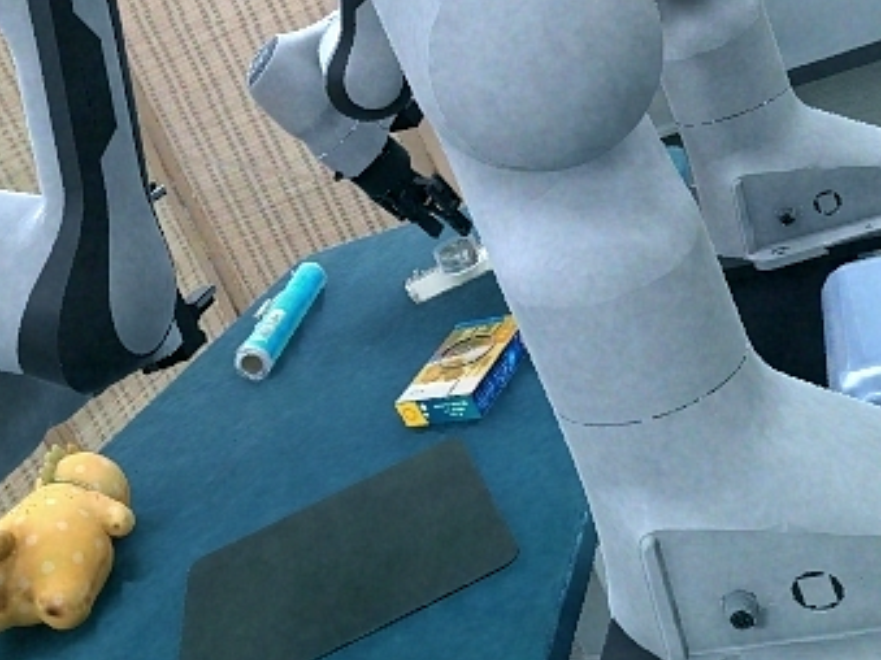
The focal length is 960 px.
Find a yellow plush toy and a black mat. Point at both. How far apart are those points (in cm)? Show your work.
Yellow plush toy: at (53, 552), depth: about 82.2 cm
Black mat: at (435, 531), depth: about 72.6 cm
Gap in the image plane: about 32.5 cm
Depth gap = 82.2 - 72.6 = 9.6 cm
Distance = sqrt(gap in the image plane^2 + depth gap^2) = sqrt(32.5^2 + 9.6^2) = 33.9 cm
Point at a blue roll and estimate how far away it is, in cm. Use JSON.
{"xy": [287, 313], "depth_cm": 131.0}
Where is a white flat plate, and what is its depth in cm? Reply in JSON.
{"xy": [419, 289], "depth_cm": 127.3}
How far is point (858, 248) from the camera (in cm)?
86.2
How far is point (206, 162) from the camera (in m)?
1.862
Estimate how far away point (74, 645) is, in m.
0.798
